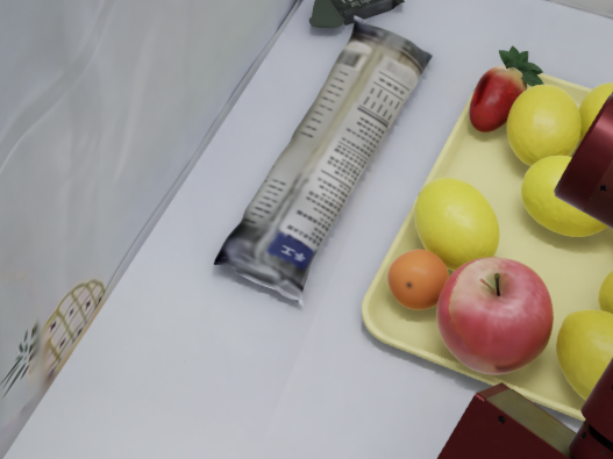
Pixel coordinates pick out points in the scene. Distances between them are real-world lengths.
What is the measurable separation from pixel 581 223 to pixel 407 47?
23.7 cm

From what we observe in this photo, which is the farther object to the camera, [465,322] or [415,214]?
[415,214]

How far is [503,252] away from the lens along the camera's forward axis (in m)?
0.95

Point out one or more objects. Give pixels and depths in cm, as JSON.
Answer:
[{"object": "small orange fruit", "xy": [415, 289], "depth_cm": 88.7}, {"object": "red strawberry", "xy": [493, 101], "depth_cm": 100.2}, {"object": "yellow lemon", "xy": [553, 116], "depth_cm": 96.2}, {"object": "red apple", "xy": [494, 309], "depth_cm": 83.6}]

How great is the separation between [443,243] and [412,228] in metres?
0.06

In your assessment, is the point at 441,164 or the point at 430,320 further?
the point at 441,164

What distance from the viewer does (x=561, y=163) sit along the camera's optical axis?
3.061 feet

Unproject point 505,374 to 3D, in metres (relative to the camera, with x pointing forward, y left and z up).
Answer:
(0.885, -0.143, -0.105)

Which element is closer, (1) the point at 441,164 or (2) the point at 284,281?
(2) the point at 284,281

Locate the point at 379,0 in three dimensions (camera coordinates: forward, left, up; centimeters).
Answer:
(110.5, -6.6, 20.7)

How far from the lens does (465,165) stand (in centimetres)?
100.5

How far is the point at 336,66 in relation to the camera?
1048 mm

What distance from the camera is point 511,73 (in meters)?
1.01

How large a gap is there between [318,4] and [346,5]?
2.6 cm

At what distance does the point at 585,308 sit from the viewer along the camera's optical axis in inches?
36.22

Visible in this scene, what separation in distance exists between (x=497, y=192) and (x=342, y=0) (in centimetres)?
24.5

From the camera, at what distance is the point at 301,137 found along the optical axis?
99.5 cm

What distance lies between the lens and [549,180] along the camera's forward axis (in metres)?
0.93
